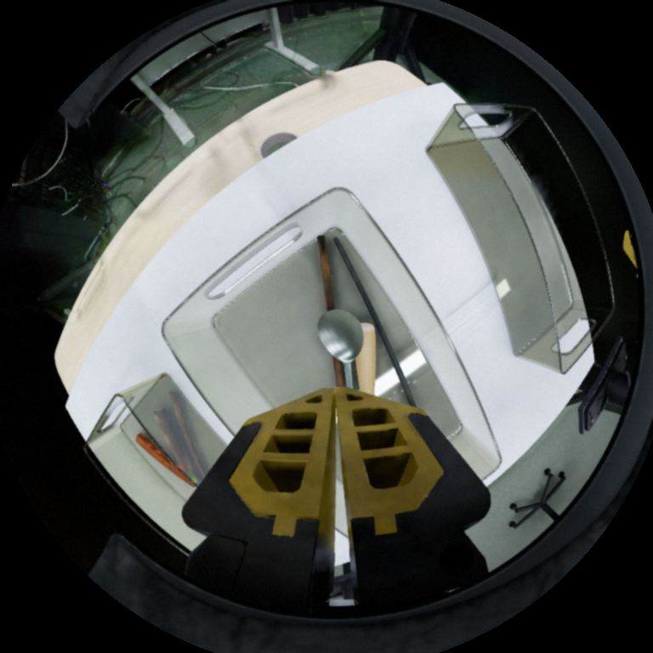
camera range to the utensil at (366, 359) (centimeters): 19.3
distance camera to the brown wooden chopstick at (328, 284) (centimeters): 19.6
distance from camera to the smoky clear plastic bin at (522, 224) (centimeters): 12.7
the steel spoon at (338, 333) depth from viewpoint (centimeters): 19.4
